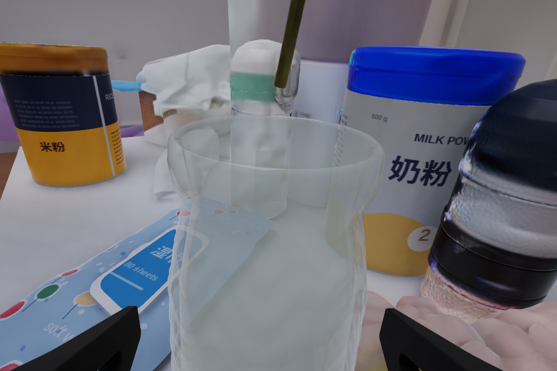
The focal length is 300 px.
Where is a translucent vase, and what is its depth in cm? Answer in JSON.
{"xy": [285, 255], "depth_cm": 6.5}
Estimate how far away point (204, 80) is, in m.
0.513
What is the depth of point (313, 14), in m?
0.300
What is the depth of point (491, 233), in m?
0.184
